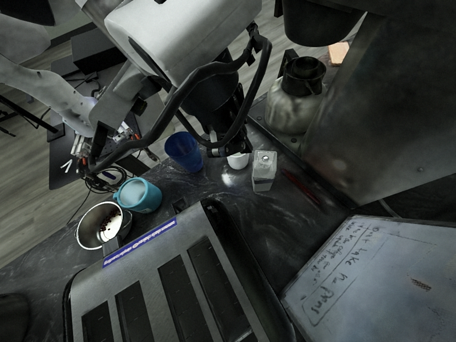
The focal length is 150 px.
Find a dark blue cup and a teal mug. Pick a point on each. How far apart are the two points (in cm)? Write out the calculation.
Dark blue cup: at (177, 149), depth: about 45.7 cm
Teal mug: at (139, 189), depth: about 45.8 cm
Offset in the image plane: about 16.2 cm
Depth offset = 45.8 - 45.7 = 0.1 cm
Straight-line distance = sqrt(offset in the image plane^2 + depth offset^2) = sqrt(16.2^2 + 0.1^2) = 16.2 cm
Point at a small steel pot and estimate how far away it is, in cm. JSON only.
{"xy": [120, 225], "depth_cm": 39.5}
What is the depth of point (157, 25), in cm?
7.3
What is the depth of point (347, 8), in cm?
20.4
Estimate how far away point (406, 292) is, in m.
0.197
